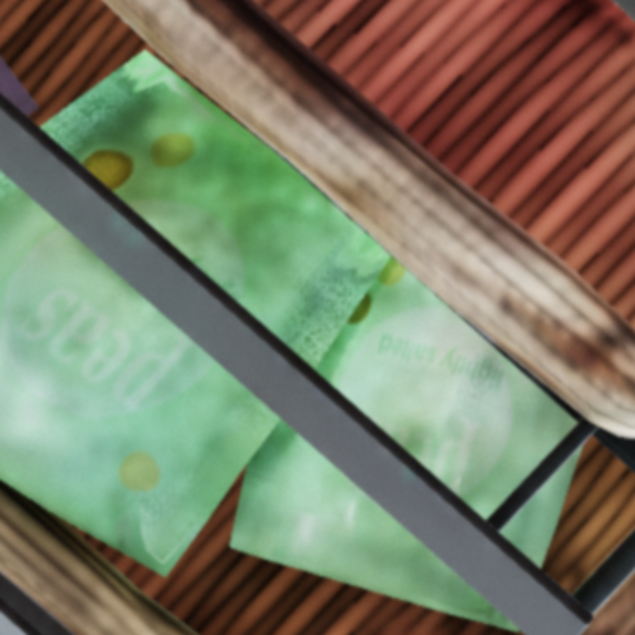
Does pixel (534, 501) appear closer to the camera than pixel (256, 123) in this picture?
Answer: nope
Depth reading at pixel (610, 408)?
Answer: 67.7cm
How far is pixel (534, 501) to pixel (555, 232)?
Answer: 13.2cm
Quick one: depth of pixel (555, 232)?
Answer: 70.7cm
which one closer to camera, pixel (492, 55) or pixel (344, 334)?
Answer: pixel (492, 55)
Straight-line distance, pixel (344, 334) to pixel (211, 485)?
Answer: 3.9cm
